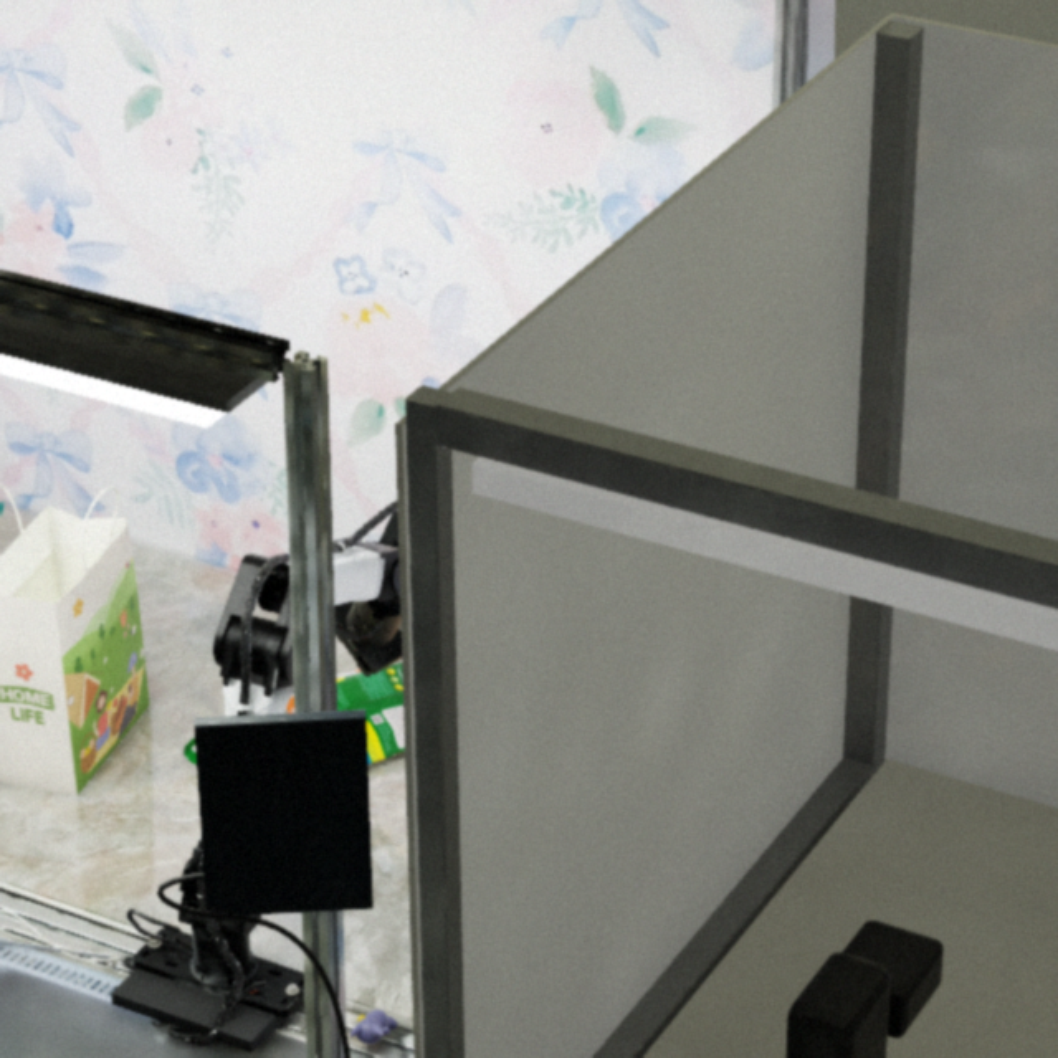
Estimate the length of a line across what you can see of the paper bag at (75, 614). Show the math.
Physical size ≈ 34.0 cm
Endpoints: (75, 515), (75, 795)
Size in pixels = 795 − 515 = 280 px
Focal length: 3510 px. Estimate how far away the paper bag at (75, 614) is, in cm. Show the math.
Depth = focal length × physical size / size in pixels = 3510 × 34.0 / 280 = 426.2 cm
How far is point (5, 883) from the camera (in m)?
4.051
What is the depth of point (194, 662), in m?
4.457
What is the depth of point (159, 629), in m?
4.525
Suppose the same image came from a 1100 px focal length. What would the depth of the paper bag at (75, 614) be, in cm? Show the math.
Depth = focal length × physical size / size in pixels = 1100 × 34.0 / 280 = 133.6 cm
